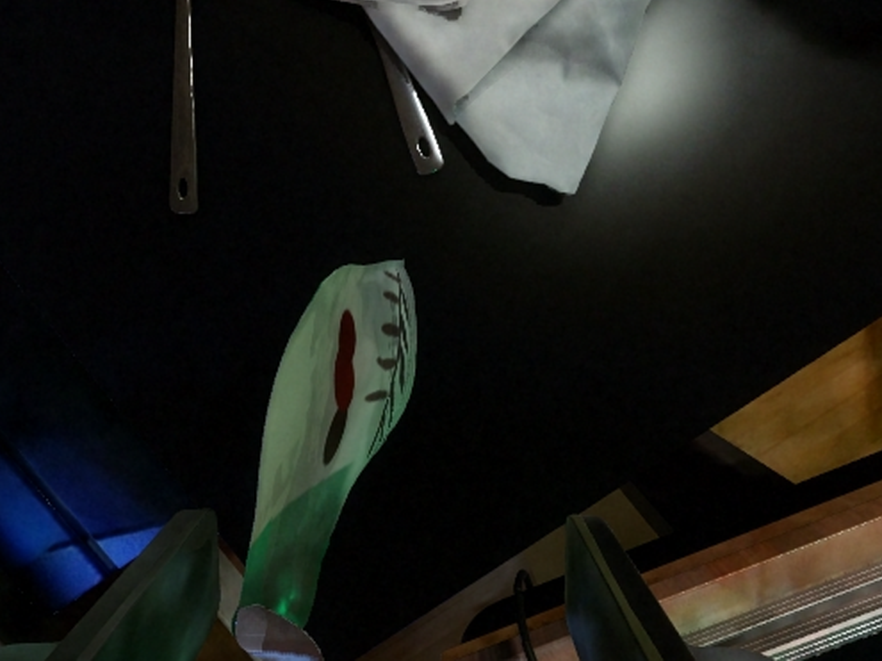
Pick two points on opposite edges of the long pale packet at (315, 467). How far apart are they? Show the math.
Physical size: about 16.3 cm
Edge pixels: (254, 655), (383, 262)
Size in the image = sqrt((383 - 254)^2 + (655 - 262)^2) = 414 px
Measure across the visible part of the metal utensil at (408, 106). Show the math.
Physical size: about 9.0 cm
Edge pixels: (384, 37), (432, 172)
Size in the image = sqrt((432 - 384)^2 + (172 - 37)^2) = 143 px
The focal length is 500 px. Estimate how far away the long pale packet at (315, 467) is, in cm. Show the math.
Distance = focal length * physical size / size in the image = 500 * 16.3 / 414 = 19.7 cm
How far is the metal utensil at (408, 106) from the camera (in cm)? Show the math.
Distance = focal length * physical size / size in the image = 500 * 9.0 / 143 = 31.5 cm
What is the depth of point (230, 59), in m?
0.325
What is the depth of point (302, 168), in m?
0.334
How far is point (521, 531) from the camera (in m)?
0.368
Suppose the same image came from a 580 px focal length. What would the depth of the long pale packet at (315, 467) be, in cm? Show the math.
Distance = focal length * physical size / size in the image = 580 * 16.3 / 414 = 22.8 cm
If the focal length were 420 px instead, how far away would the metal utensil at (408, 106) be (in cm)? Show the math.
Distance = focal length * physical size / size in the image = 420 * 9.0 / 143 = 26.4 cm
